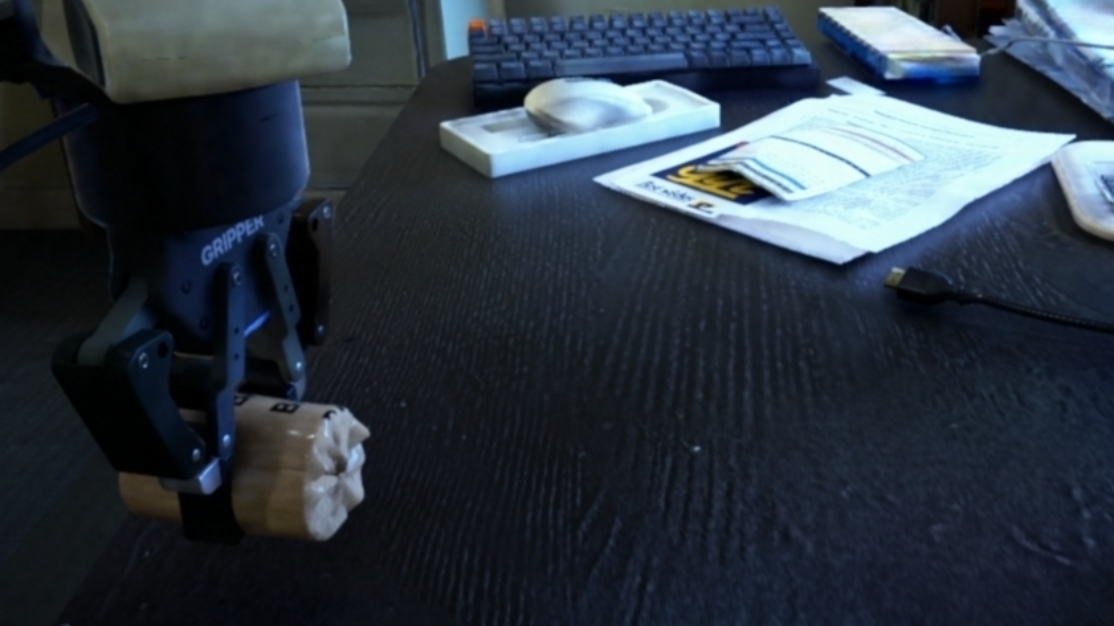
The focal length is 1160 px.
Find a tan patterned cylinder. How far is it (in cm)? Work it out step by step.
Pixel: (309, 489)
Opposite edges: (288, 538), (303, 402)
Span in pixels = √((303 − 288)² + (538 − 402)²) = 137 px
Actual span ≈ 4.8 cm
Depth = focal length × actual span ÷ span in pixels = 1160 × 4.8 ÷ 137 = 40.6 cm
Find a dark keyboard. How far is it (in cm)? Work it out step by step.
Pixel: (709, 46)
Opposite edges: (469, 64), (802, 43)
Span in pixels = √((802 − 469)² + (64 − 43)²) = 334 px
Actual span ≈ 30.1 cm
Depth = focal length × actual span ÷ span in pixels = 1160 × 30.1 ÷ 334 = 104.5 cm
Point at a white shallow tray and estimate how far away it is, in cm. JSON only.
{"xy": [666, 114], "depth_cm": 91.5}
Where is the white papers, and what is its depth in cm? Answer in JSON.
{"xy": [947, 185], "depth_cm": 78.0}
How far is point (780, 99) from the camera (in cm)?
101.0
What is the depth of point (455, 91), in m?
1.063
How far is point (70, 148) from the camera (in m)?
0.363
